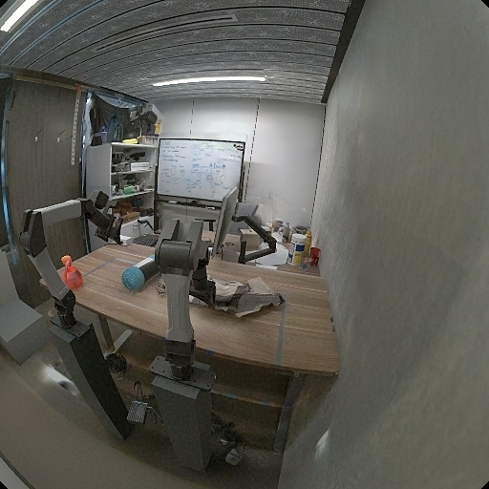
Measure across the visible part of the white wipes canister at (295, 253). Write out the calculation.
True size ≈ 22.4 cm
Edges: (293, 265), (299, 234)
Apparent size = √((299 - 293)² + (265 - 234)²) = 32 px
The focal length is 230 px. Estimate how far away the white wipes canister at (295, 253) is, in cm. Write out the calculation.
Distance = focal length · true size / apparent size = 230 · 22.4 / 32 = 161.0 cm
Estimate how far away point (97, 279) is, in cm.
104.1
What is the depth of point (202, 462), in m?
0.758
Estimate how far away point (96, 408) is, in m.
0.796
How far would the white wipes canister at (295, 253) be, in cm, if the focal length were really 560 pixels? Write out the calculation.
Distance = focal length · true size / apparent size = 560 · 22.4 / 32 = 392.0 cm
